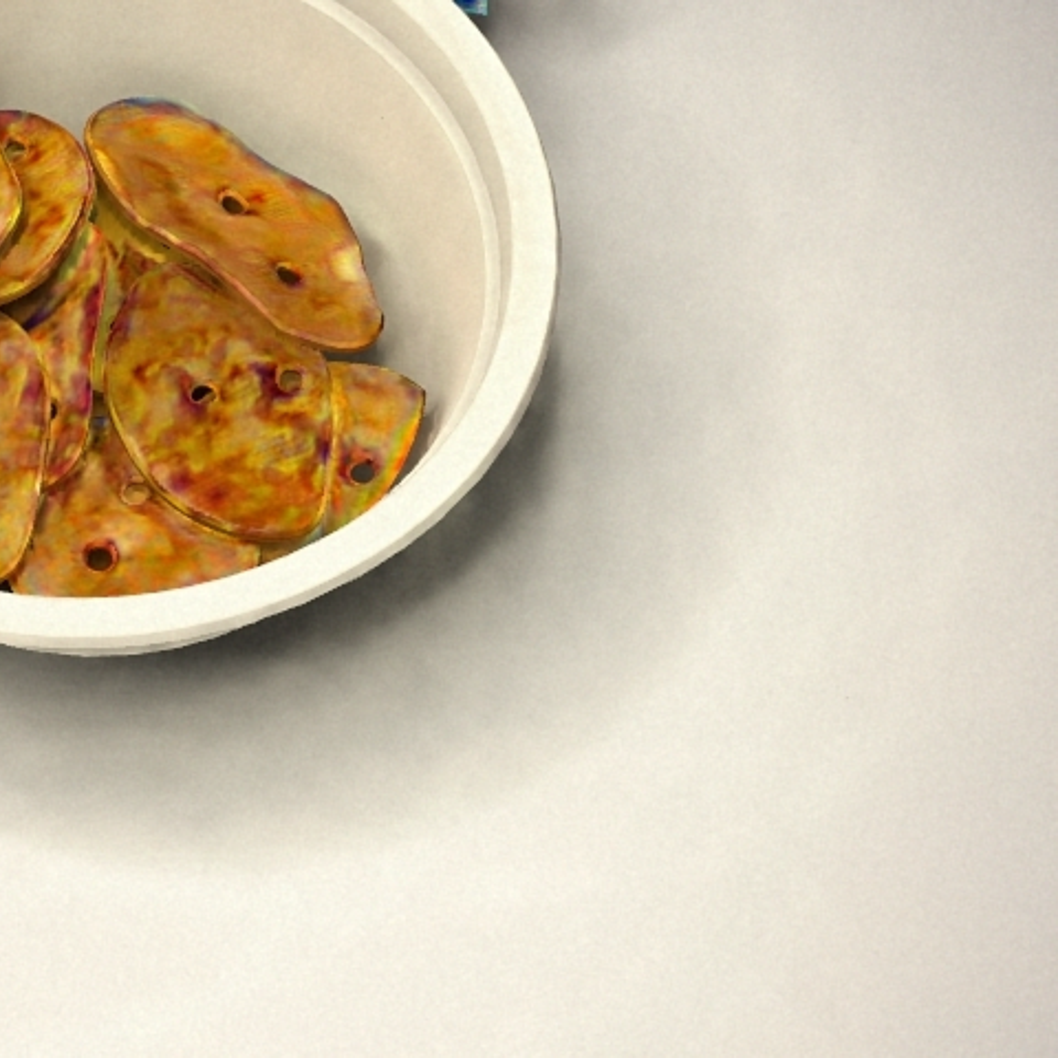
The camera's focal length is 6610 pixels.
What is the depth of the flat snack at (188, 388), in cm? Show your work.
Actual span ≈ 4.7 cm
Opposite edges: (110, 332), (327, 487)
Apparent span = √((327 − 110)² + (487 − 332)²) = 267 px
Distance from the camera = focal length × actual span ÷ apparent span = 6610 × 4.7 ÷ 267 = 116.4 cm
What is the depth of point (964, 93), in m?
1.177
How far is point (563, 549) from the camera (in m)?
1.129
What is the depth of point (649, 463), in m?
1.137
